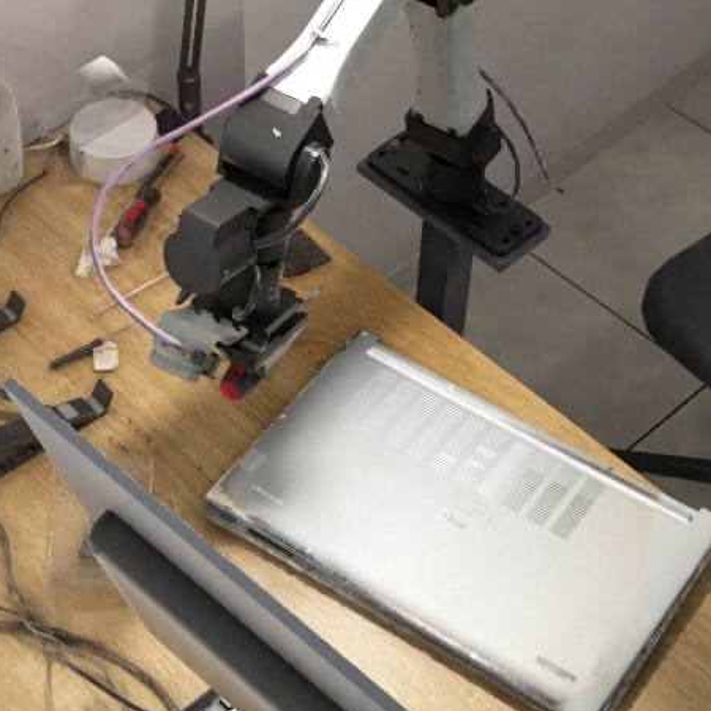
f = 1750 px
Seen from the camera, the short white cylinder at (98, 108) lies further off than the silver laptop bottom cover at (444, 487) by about 0.28 metres.
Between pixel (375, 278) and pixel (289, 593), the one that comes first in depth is pixel (289, 593).
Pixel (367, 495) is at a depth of 1.60 metres.
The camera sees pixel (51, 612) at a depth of 1.54 metres.
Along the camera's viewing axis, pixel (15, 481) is 1.63 metres out.
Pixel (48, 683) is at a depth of 1.49 metres.
